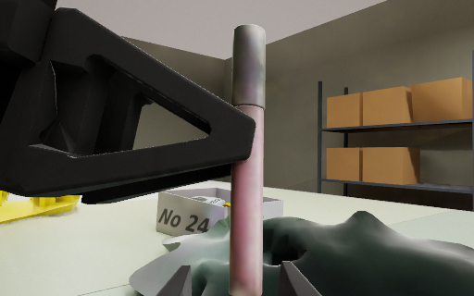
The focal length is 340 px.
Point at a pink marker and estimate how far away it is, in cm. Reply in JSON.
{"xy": [249, 282], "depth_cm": 11.5}
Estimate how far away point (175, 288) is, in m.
0.091
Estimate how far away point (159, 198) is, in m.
1.144
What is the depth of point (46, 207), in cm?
143.6
